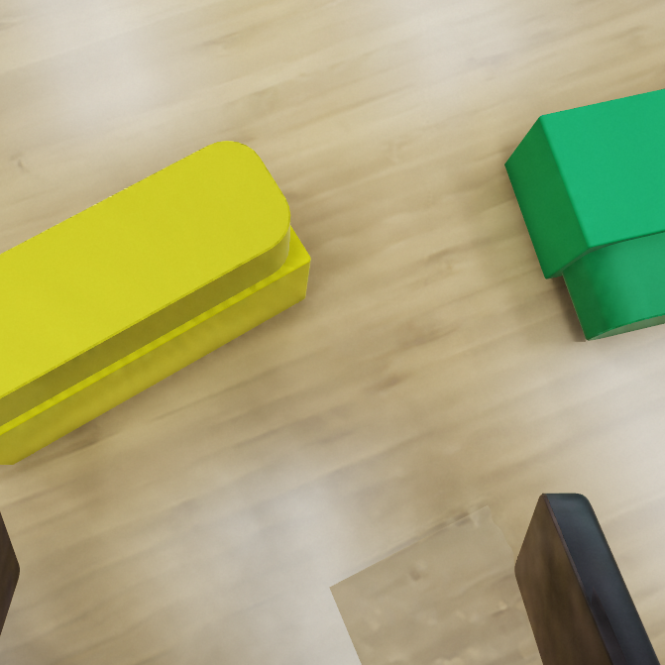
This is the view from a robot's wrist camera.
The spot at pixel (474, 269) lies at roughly 21 cm from the camera.
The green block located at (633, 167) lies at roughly 18 cm from the camera.
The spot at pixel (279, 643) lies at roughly 19 cm from the camera.
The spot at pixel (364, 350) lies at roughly 20 cm from the camera.
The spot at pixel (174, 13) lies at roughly 22 cm from the camera.
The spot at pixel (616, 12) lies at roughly 23 cm from the camera.
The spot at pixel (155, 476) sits 19 cm from the camera.
